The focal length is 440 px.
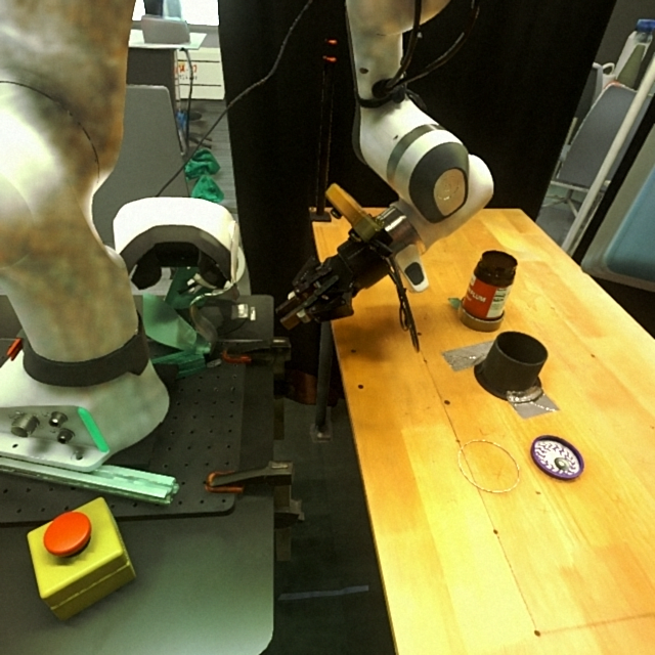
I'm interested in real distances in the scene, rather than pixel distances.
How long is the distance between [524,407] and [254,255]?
3.308 ft

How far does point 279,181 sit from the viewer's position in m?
1.262

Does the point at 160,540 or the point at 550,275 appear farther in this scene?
the point at 550,275

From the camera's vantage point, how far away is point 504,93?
1.092 m

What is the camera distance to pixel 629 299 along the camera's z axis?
1.188 m

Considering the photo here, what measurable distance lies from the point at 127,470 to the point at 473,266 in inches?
30.95

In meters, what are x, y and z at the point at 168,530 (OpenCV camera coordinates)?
(-0.183, 0.234, 0.508)

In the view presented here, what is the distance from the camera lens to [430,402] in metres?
0.665

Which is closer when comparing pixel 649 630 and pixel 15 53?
pixel 15 53

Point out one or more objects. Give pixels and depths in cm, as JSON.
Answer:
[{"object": "white vr headset", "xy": [162, 225], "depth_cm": 61.9}, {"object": "dark holder", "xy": [513, 368], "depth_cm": 65.5}, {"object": "tape roll", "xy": [490, 326], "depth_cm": 79.3}, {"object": "jar lid", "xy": [540, 444], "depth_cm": 61.7}]

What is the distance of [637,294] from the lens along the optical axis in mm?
1164

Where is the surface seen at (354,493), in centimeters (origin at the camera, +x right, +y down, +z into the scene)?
(9.1, 55.6, 147.5)

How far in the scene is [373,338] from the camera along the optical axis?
77.1cm

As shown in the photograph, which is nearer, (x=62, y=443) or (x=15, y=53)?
(x=15, y=53)

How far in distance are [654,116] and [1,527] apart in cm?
141.6

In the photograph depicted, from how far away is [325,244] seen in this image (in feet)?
3.336

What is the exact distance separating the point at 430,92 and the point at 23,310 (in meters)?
1.020

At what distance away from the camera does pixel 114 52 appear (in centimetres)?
32.2
